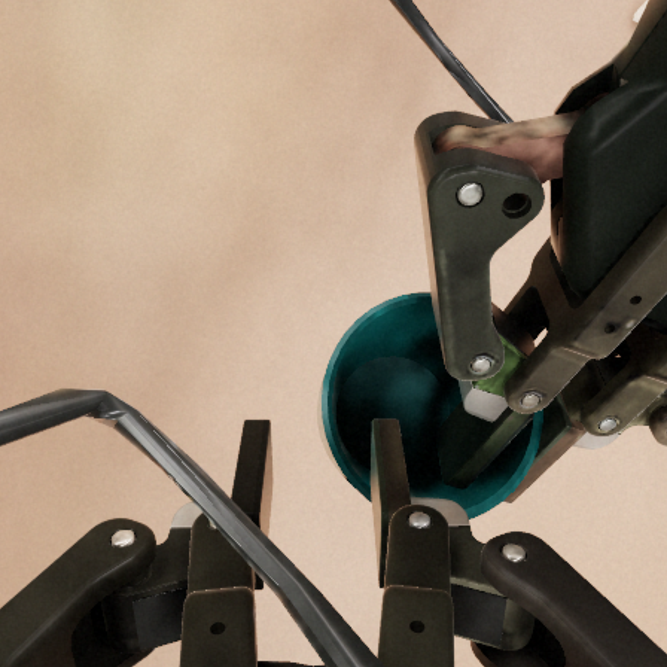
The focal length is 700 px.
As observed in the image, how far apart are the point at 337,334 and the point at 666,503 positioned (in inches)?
10.43

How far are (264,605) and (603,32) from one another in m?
0.509

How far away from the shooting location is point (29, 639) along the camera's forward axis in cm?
11.4

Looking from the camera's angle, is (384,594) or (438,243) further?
(438,243)

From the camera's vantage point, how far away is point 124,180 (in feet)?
1.580

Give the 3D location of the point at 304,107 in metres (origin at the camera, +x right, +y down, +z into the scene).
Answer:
(-0.021, -0.165, 0.515)

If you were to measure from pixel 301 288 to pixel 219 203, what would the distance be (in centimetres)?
8.2

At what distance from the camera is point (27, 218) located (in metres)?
0.465

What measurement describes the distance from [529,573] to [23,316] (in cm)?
40.5

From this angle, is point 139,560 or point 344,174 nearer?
point 139,560

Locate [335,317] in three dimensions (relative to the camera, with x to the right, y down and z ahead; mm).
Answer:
(2, -11, 488)

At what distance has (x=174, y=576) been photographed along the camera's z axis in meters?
0.135

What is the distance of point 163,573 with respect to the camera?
0.446 feet

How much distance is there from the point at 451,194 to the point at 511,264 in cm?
39.5

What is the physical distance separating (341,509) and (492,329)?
323 millimetres

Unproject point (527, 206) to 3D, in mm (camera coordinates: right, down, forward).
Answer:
(39, -26, 144)

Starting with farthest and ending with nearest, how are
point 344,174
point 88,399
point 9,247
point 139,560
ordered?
1. point 344,174
2. point 9,247
3. point 139,560
4. point 88,399

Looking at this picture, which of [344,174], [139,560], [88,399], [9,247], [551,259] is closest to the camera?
[88,399]

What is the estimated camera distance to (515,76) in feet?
1.809

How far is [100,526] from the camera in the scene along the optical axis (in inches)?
5.43

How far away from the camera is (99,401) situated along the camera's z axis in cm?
10.4

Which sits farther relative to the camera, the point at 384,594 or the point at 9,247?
the point at 9,247

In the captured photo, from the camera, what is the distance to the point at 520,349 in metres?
0.178
